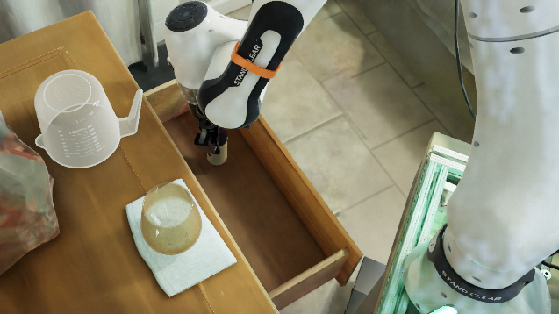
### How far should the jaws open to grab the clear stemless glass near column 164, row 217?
90 mm

